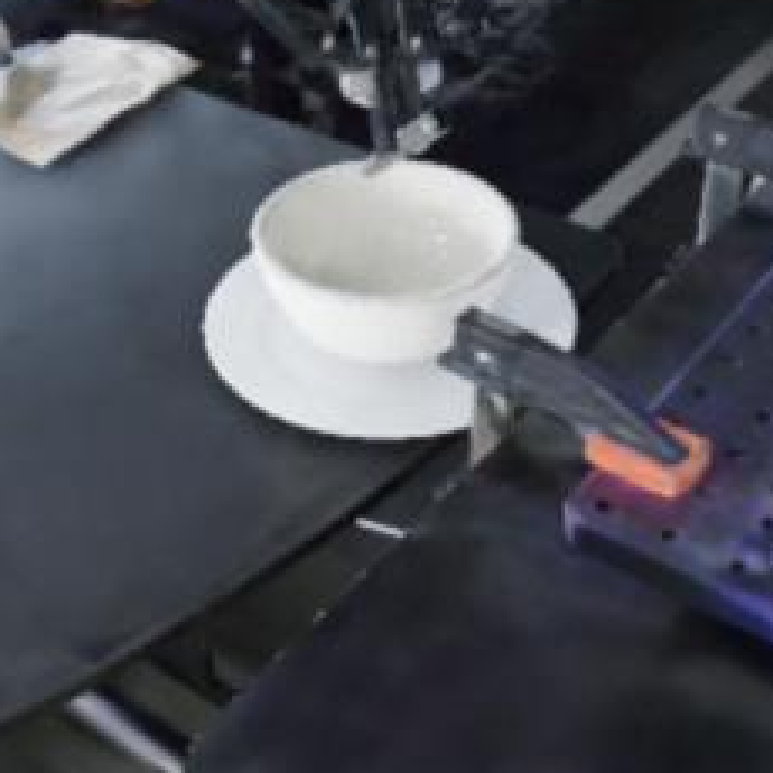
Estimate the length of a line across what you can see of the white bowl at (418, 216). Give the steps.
Real size ≈ 12.1 cm
Edges: (258, 262), (513, 262)
Apparent size = 513 − 258 = 255 px
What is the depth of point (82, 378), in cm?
67.3
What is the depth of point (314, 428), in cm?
62.5
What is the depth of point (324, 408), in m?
0.637
